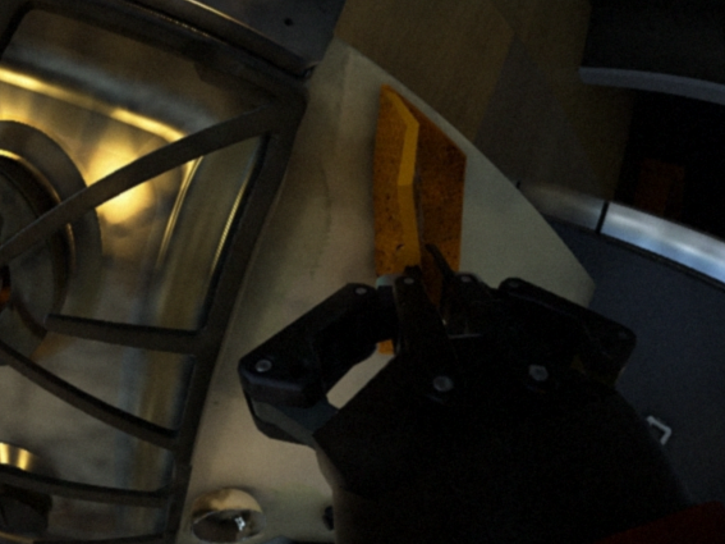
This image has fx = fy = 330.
How far from the orange coaster at column 408, row 192 is the small round cup at column 215, row 519?
a. 8 inches
b. 13 inches
b. 13 inches
Which of the orange coaster at column 408, row 192 and the small round cup at column 215, row 519 is at the front, depth-wise?
a. the small round cup
b. the orange coaster
b. the orange coaster
the depth at the point at column 42, row 208?
a. 6 inches
b. 4 inches
b. 4 inches
Please compare the point at column 403, row 127 and the point at column 384, row 288 and say which is nearer to the camera.
a. the point at column 403, row 127
b. the point at column 384, row 288
b. the point at column 384, row 288
